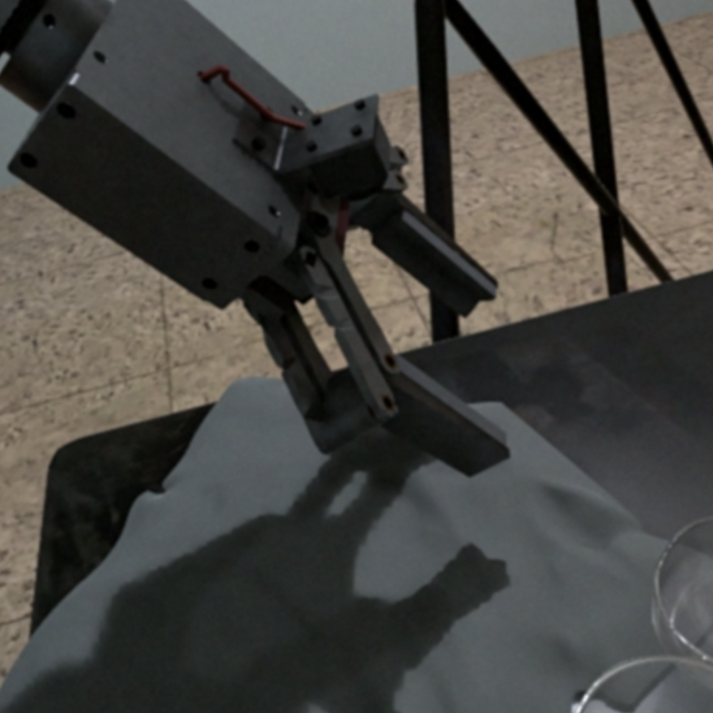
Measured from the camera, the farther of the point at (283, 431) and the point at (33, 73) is the point at (283, 431).
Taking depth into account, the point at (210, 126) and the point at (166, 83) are 2 cm apart.
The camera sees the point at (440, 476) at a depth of 37 cm.
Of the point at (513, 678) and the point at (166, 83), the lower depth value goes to the point at (166, 83).
